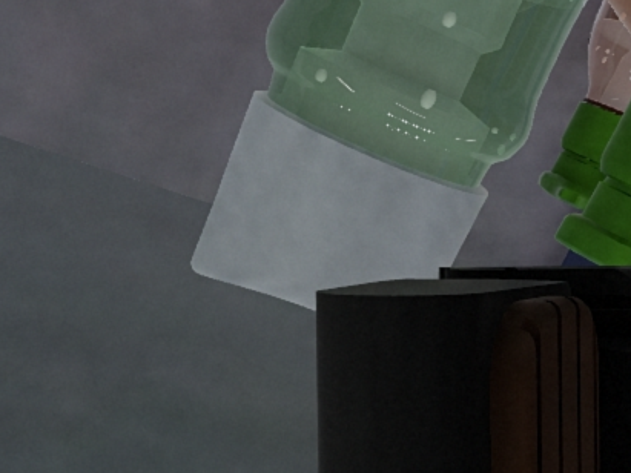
Which object lies further away from the lens, the surface at (103, 360) or the surface at (80, 45)? Use a full sentence.
Answer:
Of the surface at (103, 360) and the surface at (80, 45), the one sitting further away is the surface at (80, 45).
Which object lies further away from the lens, the surface at (34, 171) or the surface at (257, 119)? Use a full sentence.
Answer:
Of the surface at (34, 171) and the surface at (257, 119), the one sitting further away is the surface at (34, 171).
Which object lies further away from the lens, the surface at (82, 372) or the surface at (25, 191)? Use a full sentence.
Answer:
Of the surface at (82, 372) and the surface at (25, 191), the one sitting further away is the surface at (25, 191).
What distance is the surface at (379, 212) from the camera at (millimeters)? Use a full sentence.
Answer:
Along the camera's viewing axis, the surface at (379, 212) is 109 mm out.
If I drew a straight line from the surface at (34, 171) to the surface at (82, 372), how long would it be (millimeters)? Use a full sentence.
Answer:
The straight-line distance between the surface at (34, 171) and the surface at (82, 372) is 158 mm.
Please give distance of the surface at (257, 119) from the surface at (379, 212). (in millimeters) Use a full sentence.
Answer:
The surface at (379, 212) lies at a distance from the surface at (257, 119) of about 25 mm.
